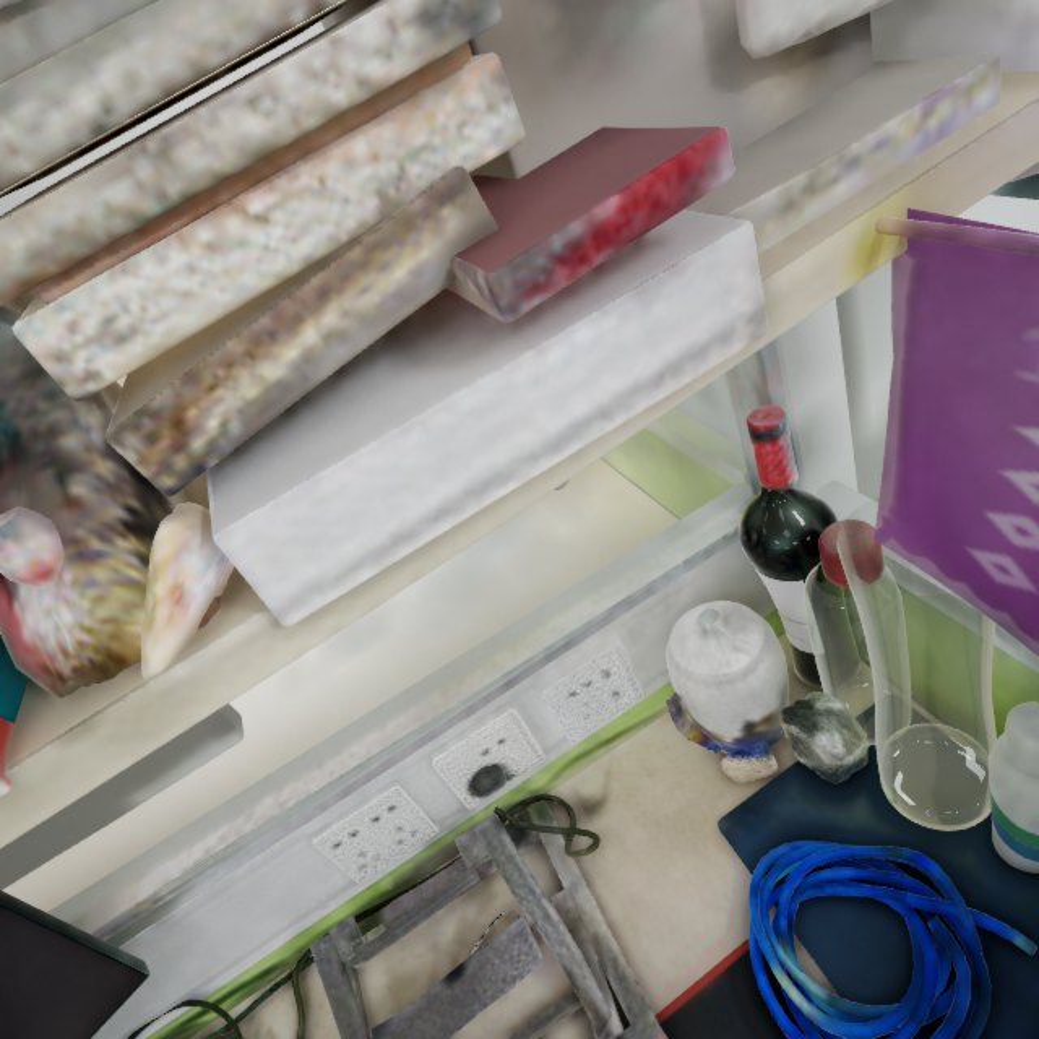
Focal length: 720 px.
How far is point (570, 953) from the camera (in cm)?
55.9
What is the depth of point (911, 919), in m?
0.515
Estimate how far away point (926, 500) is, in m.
0.348
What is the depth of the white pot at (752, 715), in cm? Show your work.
True size ≈ 9.0 cm
Opposite edges: (683, 705), (787, 673)
Size in pixels = √((787 - 683)² + (705 - 673)²) = 109 px
Distance = focal length × true size / size in pixels = 720 × 9.0 / 109 = 59.4 cm
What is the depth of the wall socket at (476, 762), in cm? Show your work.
True size ≈ 8.6 cm
Opposite edges: (446, 783), (528, 729)
Size in pixels = √((528 - 446)² + (783 - 729)²) = 98 px
Distance = focal length × true size / size in pixels = 720 × 8.6 / 98 = 63.2 cm
